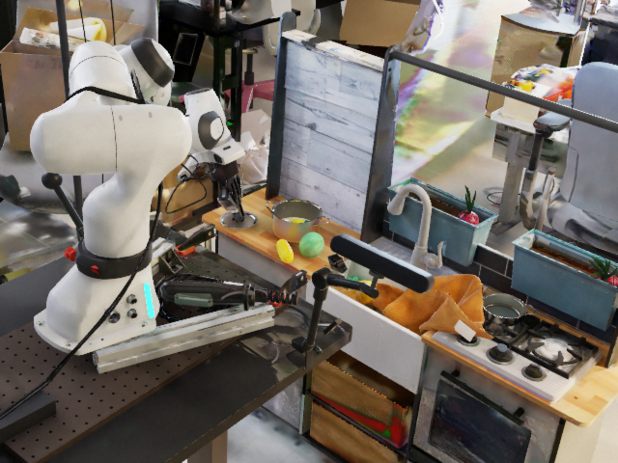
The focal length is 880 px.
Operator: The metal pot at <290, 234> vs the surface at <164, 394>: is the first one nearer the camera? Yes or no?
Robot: No
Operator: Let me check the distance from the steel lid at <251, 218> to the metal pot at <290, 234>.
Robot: Approximately 0.15 meters.
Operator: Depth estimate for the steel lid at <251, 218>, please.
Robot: Roughly 2.31 meters from the viewpoint.
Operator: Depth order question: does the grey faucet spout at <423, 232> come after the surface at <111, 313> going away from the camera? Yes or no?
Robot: Yes
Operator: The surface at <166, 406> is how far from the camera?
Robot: 1.48 meters from the camera.
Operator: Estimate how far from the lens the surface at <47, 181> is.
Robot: It's 1.86 meters away.
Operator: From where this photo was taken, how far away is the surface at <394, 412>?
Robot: That's 2.08 meters.
